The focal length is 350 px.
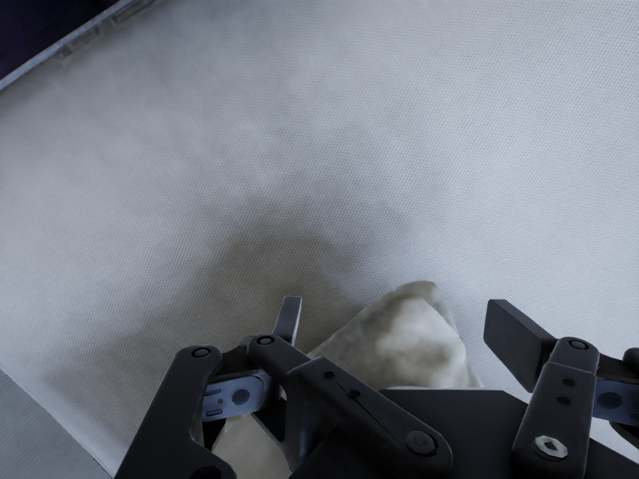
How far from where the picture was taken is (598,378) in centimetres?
10.5

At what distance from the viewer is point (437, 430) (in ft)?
0.261

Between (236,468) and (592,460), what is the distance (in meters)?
0.125

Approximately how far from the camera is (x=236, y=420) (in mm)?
166

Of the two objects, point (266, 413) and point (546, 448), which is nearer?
point (546, 448)

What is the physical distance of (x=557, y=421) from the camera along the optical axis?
74 mm

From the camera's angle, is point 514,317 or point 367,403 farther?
point 514,317

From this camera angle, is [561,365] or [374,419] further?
[561,365]

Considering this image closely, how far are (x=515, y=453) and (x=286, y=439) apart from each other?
0.057 m

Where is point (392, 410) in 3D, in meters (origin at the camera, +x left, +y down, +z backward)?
(-0.016, 0.037, -0.075)

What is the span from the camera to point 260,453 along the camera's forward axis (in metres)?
0.140

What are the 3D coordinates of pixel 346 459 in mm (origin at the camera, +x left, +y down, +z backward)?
(-6, 46, -72)

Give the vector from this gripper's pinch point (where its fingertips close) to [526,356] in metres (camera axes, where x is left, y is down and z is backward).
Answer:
(-0.041, 0.010, 0.044)

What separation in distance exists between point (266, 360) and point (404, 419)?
1.70 inches

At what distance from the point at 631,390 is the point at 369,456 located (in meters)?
0.085

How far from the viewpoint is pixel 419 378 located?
0.400 ft

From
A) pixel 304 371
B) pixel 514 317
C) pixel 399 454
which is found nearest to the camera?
pixel 399 454

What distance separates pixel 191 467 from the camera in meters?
0.066

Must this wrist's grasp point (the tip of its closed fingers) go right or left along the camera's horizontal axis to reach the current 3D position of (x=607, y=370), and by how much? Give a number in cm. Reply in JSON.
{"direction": "right", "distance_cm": 5.4}

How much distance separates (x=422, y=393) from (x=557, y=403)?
0.099 ft

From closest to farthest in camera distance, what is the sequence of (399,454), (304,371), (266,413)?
(399,454) < (304,371) < (266,413)

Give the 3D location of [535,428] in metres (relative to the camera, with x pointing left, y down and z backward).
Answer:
(-0.045, 0.040, -0.073)

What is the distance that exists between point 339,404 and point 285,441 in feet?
0.098

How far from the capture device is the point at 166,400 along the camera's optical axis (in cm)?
8.5

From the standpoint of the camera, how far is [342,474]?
2.71 inches

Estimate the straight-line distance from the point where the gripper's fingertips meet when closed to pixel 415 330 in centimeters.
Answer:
4.1
